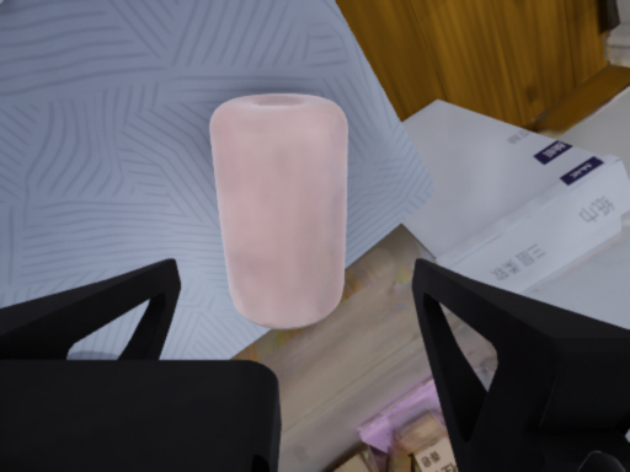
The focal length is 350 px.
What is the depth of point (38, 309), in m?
0.079
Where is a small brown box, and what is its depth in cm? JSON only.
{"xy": [414, 432], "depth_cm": 52.8}
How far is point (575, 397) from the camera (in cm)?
6.6
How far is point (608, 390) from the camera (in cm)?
6.5
